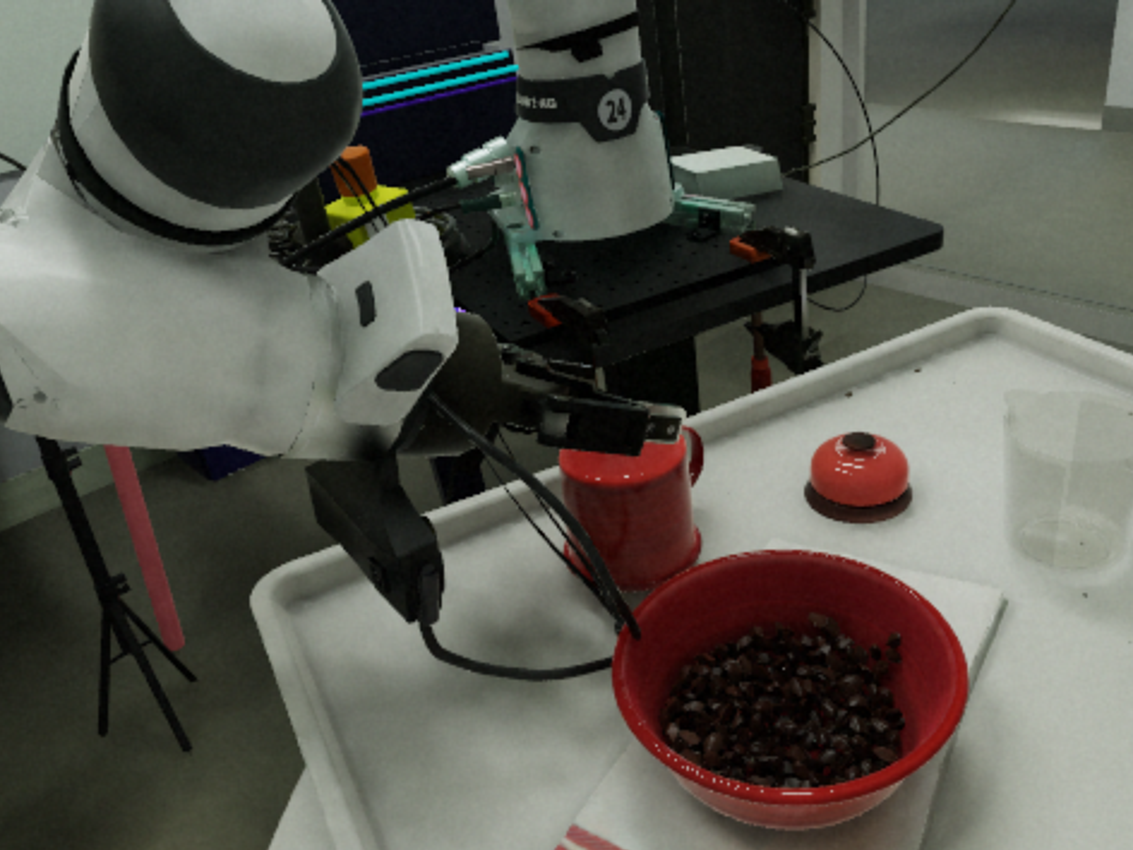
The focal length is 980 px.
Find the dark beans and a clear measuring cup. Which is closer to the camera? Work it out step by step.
Dark beans: pixel (764, 733), depth ≈ 48.5 cm
Clear measuring cup: pixel (1050, 438), depth ≈ 60.1 cm
Depths: 48.5 < 60.1
Closer: dark beans
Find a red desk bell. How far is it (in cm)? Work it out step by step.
Pixel: (872, 491)
Endpoints: (809, 477), (909, 477)
Size in pixels = 909 - 809 = 100 px
Real size ≈ 6.4 cm
Distance = focal length · real size / size in pixels = 980 · 6.4 / 100 = 62.7 cm
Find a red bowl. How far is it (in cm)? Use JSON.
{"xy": [937, 683], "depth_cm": 45.5}
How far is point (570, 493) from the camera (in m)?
0.60
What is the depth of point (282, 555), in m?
1.97
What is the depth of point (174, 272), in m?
0.40
